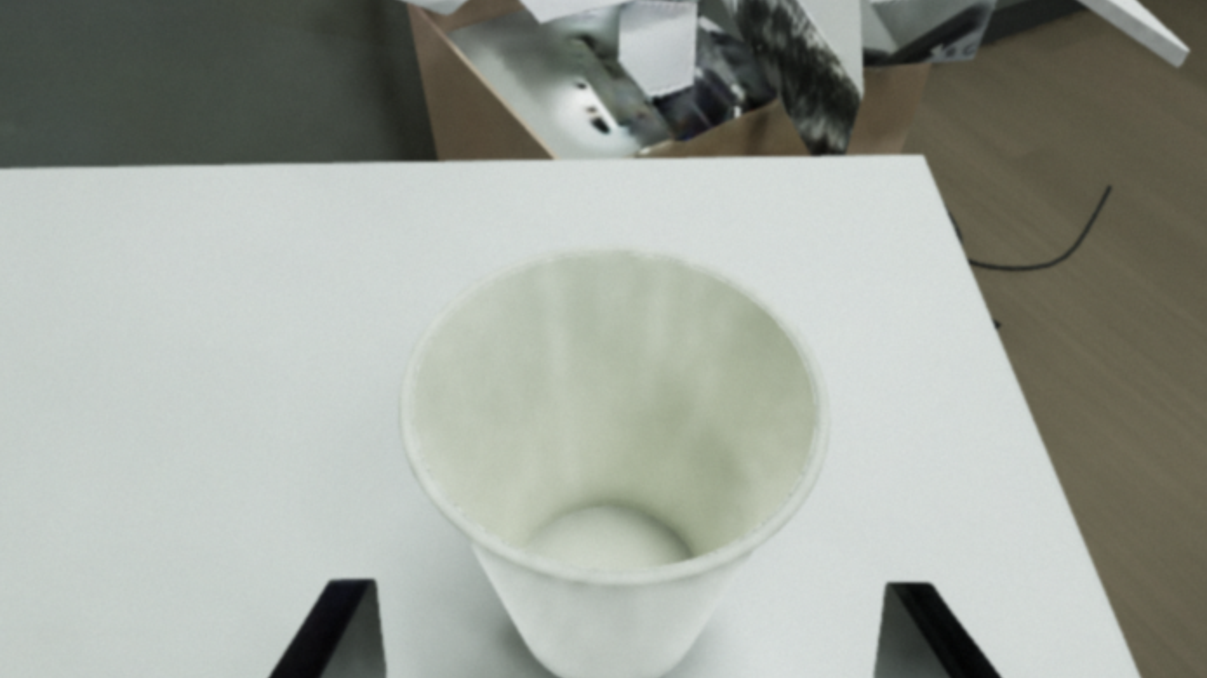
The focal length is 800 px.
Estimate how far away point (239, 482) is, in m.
0.279
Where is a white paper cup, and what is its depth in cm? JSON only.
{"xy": [531, 400], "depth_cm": 21.9}
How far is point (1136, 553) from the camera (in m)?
1.081
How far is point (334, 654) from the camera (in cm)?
11.3
